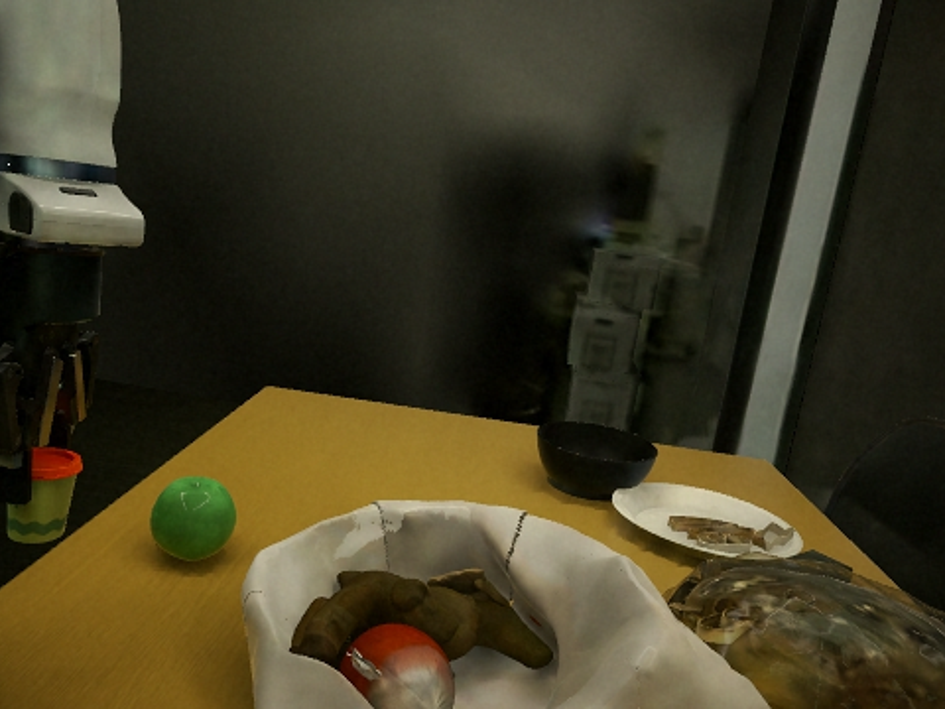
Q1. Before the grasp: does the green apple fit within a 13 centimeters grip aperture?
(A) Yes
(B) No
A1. (A) Yes

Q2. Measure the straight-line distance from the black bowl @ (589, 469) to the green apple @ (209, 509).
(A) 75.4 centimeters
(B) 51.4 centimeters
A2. (B) 51.4 centimeters

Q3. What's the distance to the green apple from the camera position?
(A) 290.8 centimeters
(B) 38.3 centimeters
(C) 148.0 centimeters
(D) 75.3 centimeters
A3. (D) 75.3 centimeters

